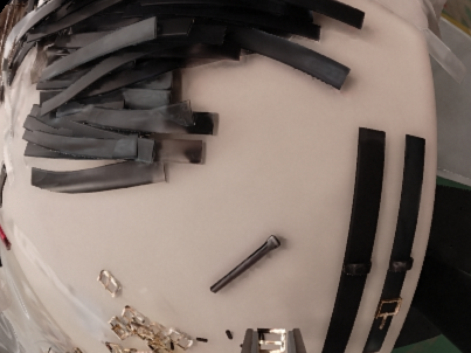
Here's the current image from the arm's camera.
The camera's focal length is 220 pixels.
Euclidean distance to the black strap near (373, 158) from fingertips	14.1cm
